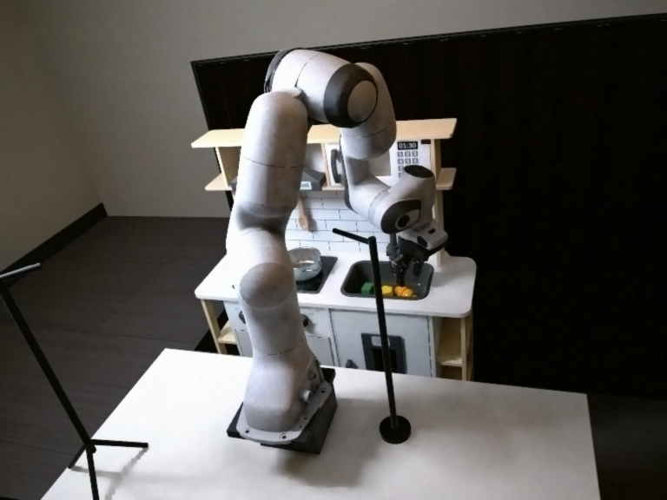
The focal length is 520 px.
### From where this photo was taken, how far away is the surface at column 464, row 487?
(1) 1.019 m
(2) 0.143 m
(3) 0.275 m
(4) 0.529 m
(1)

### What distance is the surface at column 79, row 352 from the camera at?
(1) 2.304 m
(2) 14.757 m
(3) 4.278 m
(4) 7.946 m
(1)

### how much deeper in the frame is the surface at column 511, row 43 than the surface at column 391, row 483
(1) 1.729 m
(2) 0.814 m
(2)

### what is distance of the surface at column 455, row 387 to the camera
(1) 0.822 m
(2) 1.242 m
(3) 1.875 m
(2)

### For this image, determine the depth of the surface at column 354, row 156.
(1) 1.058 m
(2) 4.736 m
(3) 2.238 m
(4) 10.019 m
(1)

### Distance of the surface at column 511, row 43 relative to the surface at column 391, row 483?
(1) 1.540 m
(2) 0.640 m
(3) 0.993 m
(1)

